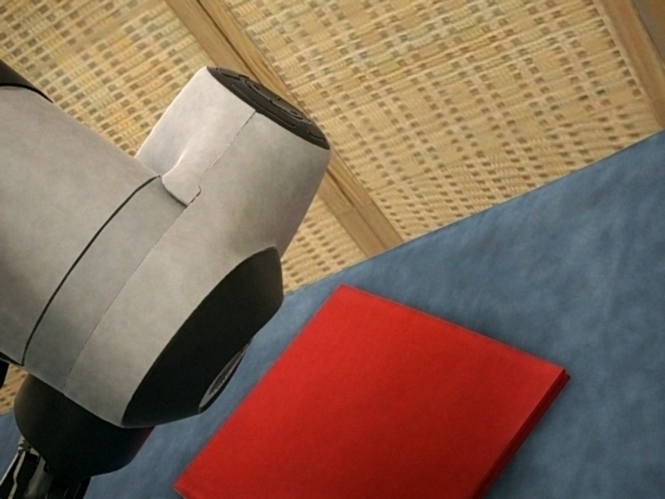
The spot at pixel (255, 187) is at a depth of 394 millimetres.
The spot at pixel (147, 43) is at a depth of 1010 millimetres.
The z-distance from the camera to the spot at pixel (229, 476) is 618 millimetres.
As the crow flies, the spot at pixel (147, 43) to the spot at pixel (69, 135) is 676 millimetres.
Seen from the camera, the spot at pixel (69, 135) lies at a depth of 366 millimetres.
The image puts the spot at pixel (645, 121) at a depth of 799 millimetres.
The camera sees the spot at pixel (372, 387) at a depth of 600 millimetres.
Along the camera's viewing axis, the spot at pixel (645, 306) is 529 millimetres out.
